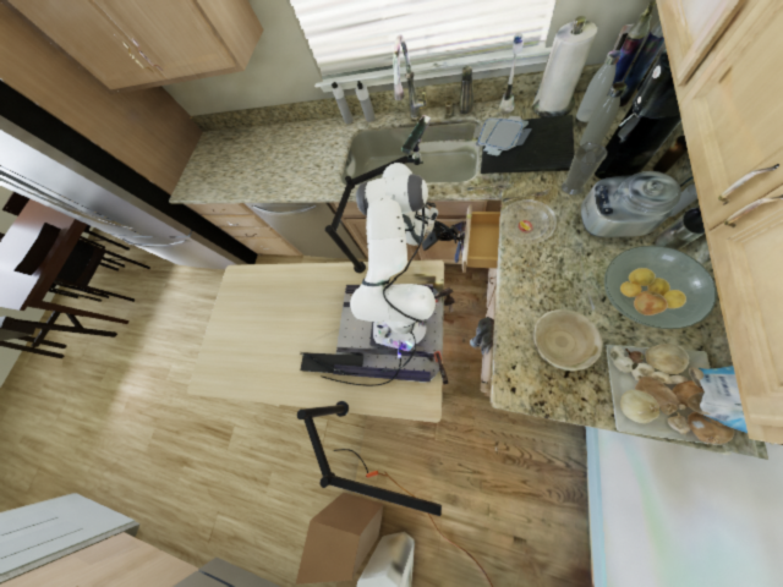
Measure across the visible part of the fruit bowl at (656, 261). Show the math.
Actual size ≈ 28.5 cm
Edges: (660, 246), (660, 328)
Size in pixels = 328 - 246 = 82 px
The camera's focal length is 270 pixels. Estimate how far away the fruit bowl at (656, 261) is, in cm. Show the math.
Depth = focal length · actual size / size in pixels = 270 · 28.5 / 82 = 93.8 cm
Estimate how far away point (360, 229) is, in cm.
178.9
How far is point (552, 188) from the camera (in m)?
1.18
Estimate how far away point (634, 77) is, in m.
1.13
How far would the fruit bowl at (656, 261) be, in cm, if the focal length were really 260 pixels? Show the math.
Depth = focal length · actual size / size in pixels = 260 · 28.5 / 82 = 90.4 cm
